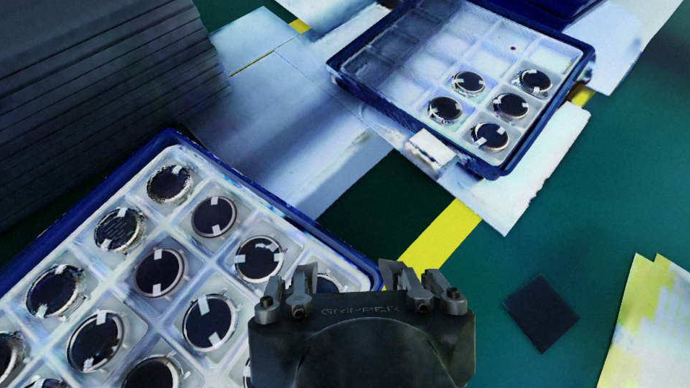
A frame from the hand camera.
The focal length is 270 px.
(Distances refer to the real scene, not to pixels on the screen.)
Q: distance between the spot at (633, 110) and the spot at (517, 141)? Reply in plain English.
The distance is about 219 millimeters.
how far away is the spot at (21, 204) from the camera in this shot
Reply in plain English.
298 millimeters, roughly.
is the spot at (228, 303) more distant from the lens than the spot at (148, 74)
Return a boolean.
False
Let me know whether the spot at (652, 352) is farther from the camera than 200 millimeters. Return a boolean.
True
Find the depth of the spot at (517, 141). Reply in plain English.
The spot at (517, 141) sits about 343 millimeters away.
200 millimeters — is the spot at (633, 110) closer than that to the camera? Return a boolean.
False
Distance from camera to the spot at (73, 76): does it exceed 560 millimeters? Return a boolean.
False
